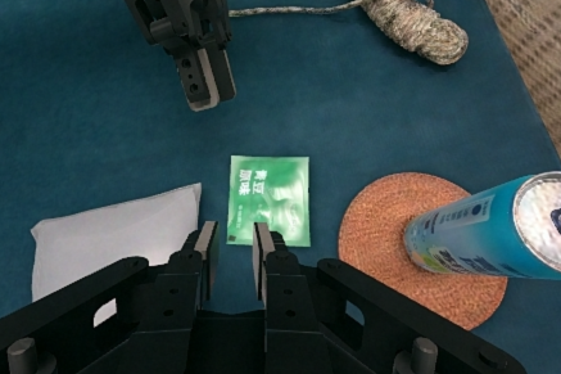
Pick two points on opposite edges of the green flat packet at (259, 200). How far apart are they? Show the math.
Real size ~ 8.6 cm
Edge pixels: (229, 200), (307, 201)
Apparent size = sqrt((307 - 229)**2 + (201 - 200)**2) = 78 px
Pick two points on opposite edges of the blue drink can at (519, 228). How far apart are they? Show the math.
Real size ~ 5.7 cm
Edge pixels: (519, 177), (519, 277)
Apparent size = 277 - 177 = 100 px
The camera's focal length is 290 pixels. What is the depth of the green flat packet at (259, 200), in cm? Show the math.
Distance = focal length * real size / apparent size = 290 * 8.6 / 78 = 32.0 cm
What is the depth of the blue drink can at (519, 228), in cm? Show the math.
Distance = focal length * real size / apparent size = 290 * 5.7 / 100 = 16.5 cm
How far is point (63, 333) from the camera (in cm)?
7.7
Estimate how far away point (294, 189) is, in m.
0.31
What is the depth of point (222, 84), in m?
0.24
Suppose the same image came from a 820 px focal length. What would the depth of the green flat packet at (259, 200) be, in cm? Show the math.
Distance = focal length * real size / apparent size = 820 * 8.6 / 78 = 90.4 cm
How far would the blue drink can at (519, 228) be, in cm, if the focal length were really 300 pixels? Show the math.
Distance = focal length * real size / apparent size = 300 * 5.7 / 100 = 17.1 cm
